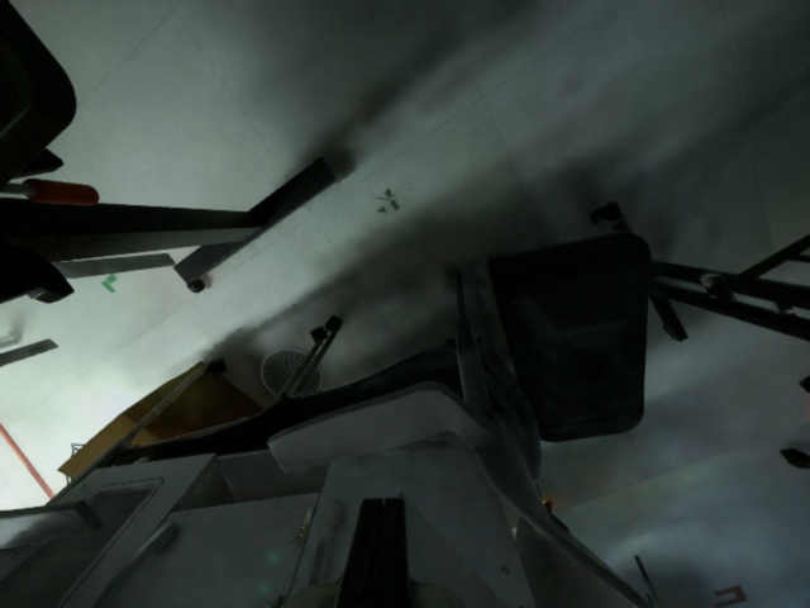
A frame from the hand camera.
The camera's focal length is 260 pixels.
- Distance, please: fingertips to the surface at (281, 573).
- roughly 358mm
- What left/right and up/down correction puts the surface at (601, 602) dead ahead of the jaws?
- 242mm to the right / 264mm down
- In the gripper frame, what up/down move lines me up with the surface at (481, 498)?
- 163mm down
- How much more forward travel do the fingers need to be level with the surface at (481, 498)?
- roughly 278mm
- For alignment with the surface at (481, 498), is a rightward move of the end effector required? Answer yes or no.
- yes
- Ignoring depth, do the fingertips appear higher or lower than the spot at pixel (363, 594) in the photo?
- higher
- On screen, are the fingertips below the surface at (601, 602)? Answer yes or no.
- no
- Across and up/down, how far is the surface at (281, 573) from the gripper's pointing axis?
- 138mm to the left / 224mm down
